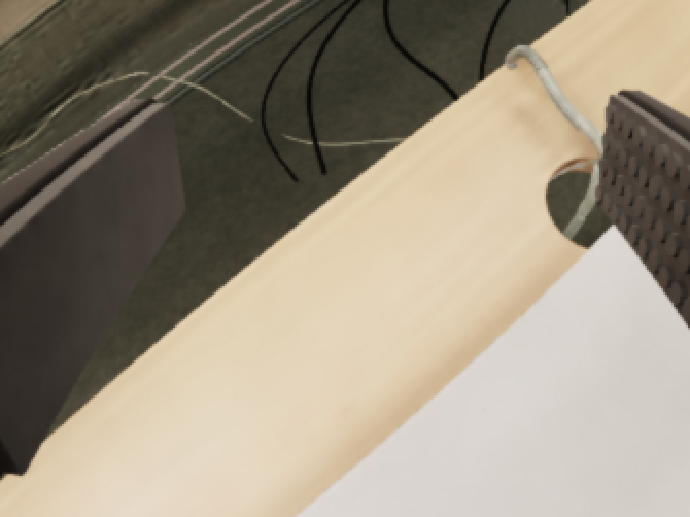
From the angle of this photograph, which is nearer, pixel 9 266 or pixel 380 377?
pixel 9 266

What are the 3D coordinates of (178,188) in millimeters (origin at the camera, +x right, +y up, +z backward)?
(-29, 12, -99)

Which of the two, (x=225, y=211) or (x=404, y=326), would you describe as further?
(x=225, y=211)

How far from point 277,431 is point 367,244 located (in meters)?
0.092

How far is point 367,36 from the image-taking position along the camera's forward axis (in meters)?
1.056

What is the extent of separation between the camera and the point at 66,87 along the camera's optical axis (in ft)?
3.502

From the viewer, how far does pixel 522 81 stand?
0.287 meters

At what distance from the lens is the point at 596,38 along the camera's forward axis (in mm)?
294

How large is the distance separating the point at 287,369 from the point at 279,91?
2.813ft

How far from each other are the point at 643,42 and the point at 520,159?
0.118 meters

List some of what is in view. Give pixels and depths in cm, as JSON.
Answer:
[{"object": "cord", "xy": [569, 112], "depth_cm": 24.4}]

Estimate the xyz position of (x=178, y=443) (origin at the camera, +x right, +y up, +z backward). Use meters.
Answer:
(-0.073, -0.080, -0.240)

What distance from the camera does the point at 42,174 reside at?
0.063 meters

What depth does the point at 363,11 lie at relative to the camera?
107.7cm

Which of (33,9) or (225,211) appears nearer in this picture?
(225,211)

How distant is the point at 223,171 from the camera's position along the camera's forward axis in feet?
3.215

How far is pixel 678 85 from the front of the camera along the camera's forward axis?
28.2cm

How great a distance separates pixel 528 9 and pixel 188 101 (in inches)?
27.10
